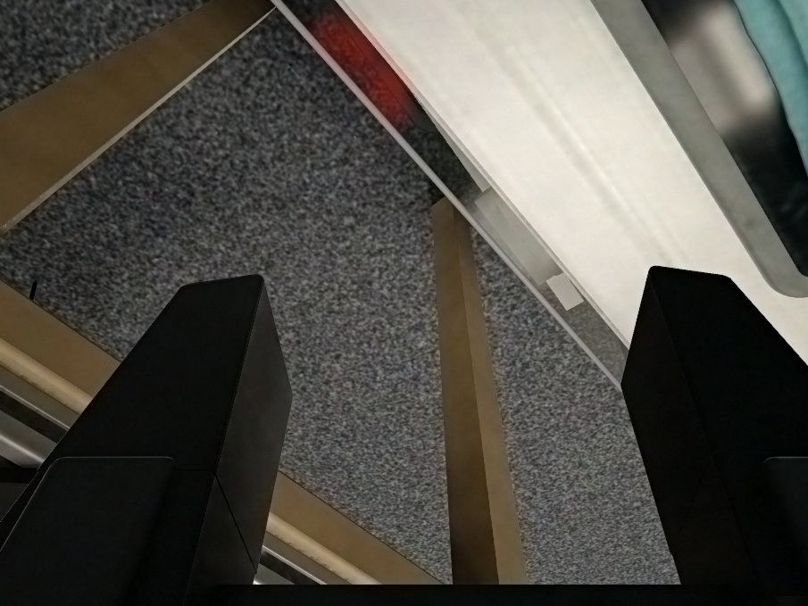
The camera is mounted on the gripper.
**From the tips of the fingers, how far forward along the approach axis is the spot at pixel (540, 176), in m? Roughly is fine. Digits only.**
0.08

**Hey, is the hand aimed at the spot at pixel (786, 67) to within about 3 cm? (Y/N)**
N

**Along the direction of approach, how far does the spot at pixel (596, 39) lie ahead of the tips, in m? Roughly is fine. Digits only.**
0.08

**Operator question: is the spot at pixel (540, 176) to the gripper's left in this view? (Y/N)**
N

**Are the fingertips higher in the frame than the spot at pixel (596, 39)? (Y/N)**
N

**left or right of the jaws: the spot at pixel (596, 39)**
right

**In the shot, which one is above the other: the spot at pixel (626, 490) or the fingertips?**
the fingertips

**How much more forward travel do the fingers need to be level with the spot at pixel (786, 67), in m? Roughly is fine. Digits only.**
0.07

